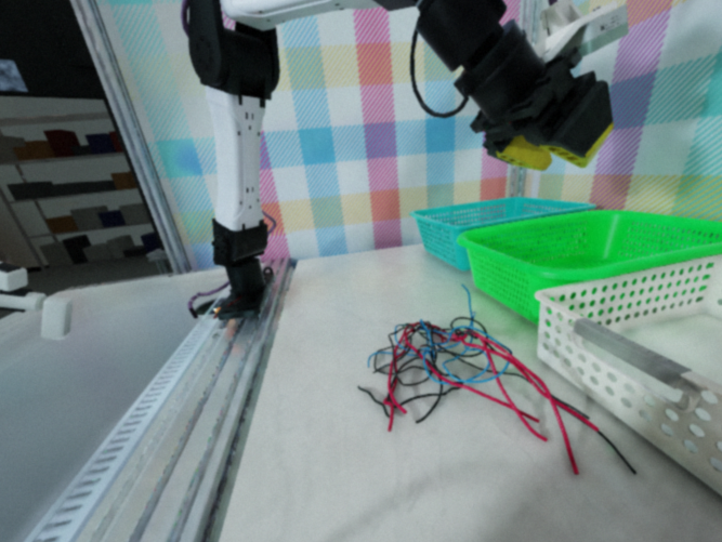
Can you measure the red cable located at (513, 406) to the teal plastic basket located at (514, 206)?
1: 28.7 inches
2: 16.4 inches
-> 1
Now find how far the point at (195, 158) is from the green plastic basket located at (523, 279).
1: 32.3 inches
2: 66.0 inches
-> 1
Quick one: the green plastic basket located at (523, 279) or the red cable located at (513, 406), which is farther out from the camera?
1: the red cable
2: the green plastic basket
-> 2
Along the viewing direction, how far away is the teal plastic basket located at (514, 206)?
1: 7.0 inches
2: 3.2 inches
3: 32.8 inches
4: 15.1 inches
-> 3
